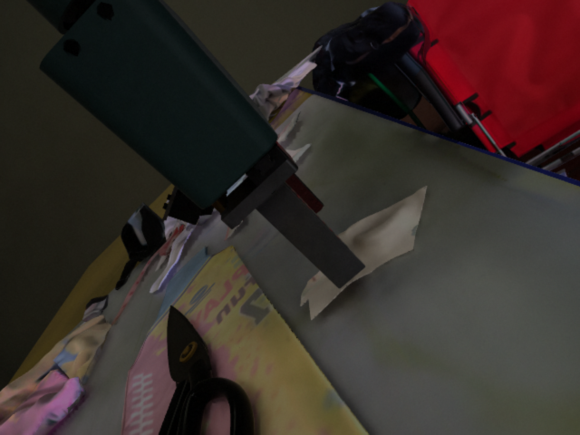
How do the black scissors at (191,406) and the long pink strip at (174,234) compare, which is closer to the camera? The black scissors.
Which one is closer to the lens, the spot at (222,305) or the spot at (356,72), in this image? Should be the spot at (222,305).
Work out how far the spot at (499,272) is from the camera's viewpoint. The camera is 176 millimetres from the spot at (499,272).
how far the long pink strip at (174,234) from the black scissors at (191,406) About 434 millimetres, straight-line.
